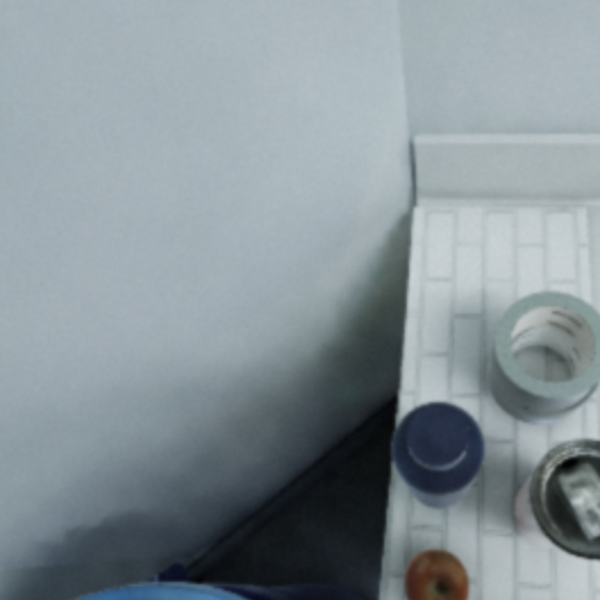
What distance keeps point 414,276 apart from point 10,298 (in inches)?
16.04

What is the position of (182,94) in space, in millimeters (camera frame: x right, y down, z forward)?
(-78, -145, 427)

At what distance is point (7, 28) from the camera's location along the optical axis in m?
0.351

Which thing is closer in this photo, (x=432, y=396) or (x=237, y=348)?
(x=432, y=396)

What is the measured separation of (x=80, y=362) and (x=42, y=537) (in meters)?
0.405

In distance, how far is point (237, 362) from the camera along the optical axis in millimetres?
732

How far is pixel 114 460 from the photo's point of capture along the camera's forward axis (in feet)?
2.429

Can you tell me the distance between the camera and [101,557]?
967 mm

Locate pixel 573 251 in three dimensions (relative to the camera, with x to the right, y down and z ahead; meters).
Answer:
(0.339, -0.058, 0.568)

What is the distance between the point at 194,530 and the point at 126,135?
3.291 feet

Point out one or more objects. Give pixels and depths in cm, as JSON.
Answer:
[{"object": "red apple", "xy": [428, 571], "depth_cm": 40.5}]

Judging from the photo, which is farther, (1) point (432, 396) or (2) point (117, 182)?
(1) point (432, 396)

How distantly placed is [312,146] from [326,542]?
1128 millimetres

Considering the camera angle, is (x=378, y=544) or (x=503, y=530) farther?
(x=378, y=544)

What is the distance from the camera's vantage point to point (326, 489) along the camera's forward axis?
53.38 inches

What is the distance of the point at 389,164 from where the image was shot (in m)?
0.606

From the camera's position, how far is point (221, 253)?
56.4 centimetres

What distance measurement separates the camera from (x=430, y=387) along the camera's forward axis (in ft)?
1.769
